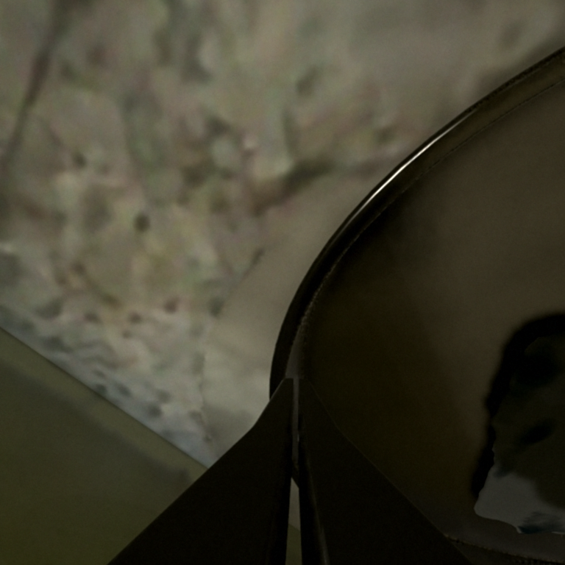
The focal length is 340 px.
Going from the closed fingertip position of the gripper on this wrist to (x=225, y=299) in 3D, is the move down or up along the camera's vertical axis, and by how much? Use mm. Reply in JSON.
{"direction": "up", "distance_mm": 28}

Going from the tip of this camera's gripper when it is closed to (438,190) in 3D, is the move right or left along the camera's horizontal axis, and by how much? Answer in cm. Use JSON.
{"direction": "right", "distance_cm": 4.5}

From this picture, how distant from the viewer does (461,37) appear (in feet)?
0.30

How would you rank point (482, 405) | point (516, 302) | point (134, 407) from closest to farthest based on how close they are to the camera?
point (516, 302), point (482, 405), point (134, 407)

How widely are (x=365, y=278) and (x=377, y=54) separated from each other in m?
0.07

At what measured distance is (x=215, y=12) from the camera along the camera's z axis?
0.10 meters

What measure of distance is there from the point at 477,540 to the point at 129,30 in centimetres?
29.1

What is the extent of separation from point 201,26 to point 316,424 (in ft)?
0.37

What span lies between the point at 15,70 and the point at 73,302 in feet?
0.32

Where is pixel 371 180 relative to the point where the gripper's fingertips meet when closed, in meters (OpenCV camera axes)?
(0.025, -0.069, 0.003)

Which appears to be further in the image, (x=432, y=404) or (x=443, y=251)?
(x=432, y=404)

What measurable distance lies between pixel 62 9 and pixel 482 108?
0.407 ft

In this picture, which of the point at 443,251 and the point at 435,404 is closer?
the point at 443,251

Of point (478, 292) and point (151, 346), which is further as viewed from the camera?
point (151, 346)

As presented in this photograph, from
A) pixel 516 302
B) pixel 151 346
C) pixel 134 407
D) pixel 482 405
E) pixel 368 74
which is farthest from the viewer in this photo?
pixel 134 407

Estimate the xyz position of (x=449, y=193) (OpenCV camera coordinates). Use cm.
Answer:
(5.3, -2.8, 10.8)

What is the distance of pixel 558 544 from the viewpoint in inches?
7.26

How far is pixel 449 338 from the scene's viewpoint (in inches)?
5.27

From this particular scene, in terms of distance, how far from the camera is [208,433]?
198 millimetres

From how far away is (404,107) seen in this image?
100 mm

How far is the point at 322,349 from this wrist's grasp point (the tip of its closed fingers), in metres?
0.04

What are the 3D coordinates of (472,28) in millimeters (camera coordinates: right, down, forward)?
(50, -66, 89)

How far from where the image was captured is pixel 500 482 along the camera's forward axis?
15.8 cm

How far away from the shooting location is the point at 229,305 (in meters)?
0.15

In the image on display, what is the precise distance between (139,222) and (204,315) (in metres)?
0.05

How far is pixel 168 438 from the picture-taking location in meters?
0.21

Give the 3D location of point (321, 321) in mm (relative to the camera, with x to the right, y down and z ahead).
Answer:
(16, 16, 142)
